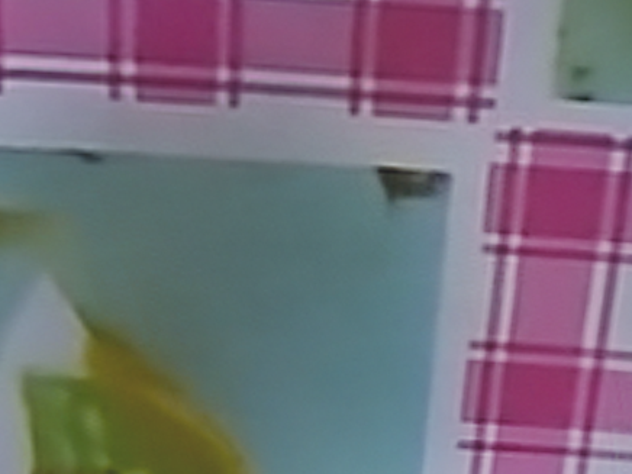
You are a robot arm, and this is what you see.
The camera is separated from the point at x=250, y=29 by 18.6 cm.
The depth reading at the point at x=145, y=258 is 19.9 cm.
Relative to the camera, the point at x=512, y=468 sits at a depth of 21.1 cm.
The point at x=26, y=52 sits 18.7 cm from the camera.
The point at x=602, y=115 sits 18.9 cm from the camera.
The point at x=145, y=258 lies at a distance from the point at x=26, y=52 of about 2.9 cm.
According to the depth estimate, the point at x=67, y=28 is 18.6 cm from the camera.
